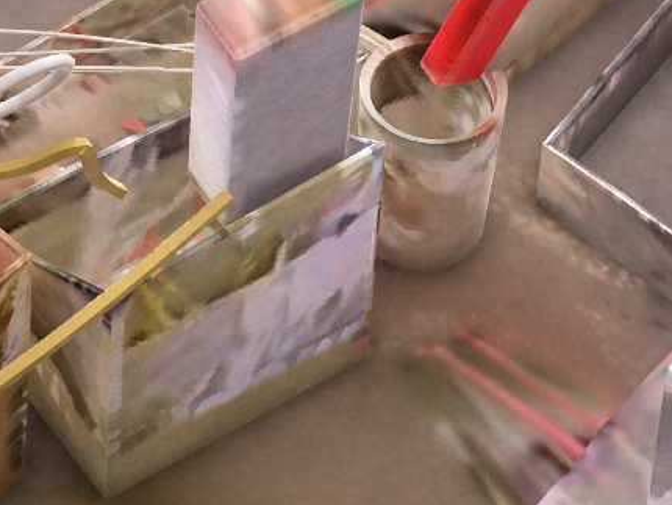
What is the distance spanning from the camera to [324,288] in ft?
5.029

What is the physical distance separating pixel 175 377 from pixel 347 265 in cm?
8.7

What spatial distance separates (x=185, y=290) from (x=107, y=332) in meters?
0.036

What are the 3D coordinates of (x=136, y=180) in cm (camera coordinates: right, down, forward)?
(-8.4, -3.0, 157.2)

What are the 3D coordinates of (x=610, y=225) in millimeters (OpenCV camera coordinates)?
(119, -12, 1621)

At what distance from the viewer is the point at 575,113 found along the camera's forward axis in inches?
64.22

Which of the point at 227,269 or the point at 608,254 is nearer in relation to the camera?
the point at 227,269

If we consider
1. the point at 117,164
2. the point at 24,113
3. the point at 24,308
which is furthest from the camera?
the point at 24,113

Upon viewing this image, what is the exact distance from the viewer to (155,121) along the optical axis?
65.57 inches

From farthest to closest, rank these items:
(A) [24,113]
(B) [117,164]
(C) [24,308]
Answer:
(A) [24,113] > (B) [117,164] > (C) [24,308]

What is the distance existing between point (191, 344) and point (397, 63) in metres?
0.176

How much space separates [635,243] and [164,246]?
0.891 ft

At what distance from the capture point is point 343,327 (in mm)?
1564

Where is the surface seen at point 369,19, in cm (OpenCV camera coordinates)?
(1.5, -10.6, 170.8)

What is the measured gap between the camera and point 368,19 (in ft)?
5.603

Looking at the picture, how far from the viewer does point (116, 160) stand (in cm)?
155.4

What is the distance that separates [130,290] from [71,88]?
0.276 metres

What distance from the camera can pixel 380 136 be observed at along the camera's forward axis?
1.565 meters

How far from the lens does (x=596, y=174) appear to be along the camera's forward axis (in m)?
1.661

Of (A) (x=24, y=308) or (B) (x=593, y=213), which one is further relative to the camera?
(B) (x=593, y=213)

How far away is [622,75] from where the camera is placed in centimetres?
166.3

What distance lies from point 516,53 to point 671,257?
0.136 m
